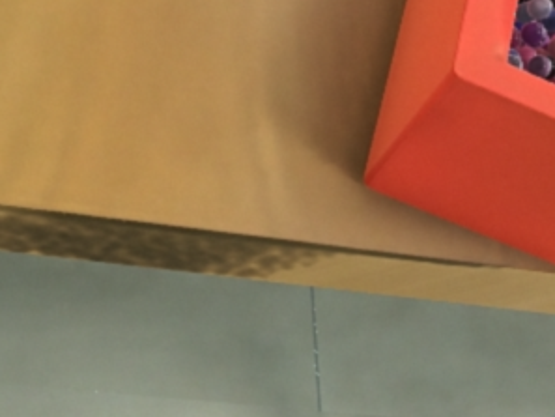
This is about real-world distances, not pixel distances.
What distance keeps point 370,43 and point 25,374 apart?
0.749 metres

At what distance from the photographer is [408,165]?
0.295 m

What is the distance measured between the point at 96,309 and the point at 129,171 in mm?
798

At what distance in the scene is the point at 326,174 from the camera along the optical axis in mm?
307

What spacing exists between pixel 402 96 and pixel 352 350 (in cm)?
85.6

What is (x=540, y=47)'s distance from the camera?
349mm

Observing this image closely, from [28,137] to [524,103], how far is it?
126 mm

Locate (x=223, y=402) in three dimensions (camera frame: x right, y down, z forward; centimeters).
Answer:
(-5.4, 19.3, 105.9)

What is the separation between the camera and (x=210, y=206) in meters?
0.289

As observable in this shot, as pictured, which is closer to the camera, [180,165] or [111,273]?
[180,165]

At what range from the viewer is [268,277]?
12.23 inches

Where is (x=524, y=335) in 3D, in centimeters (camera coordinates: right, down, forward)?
(27.6, 14.3, 122.2)

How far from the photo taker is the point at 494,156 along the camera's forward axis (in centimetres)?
28.3

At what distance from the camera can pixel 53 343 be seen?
103.0 cm

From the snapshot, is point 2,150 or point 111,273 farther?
point 111,273

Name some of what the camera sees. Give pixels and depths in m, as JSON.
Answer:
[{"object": "red tray", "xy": [453, 79], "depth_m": 0.264}]

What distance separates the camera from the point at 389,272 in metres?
0.311
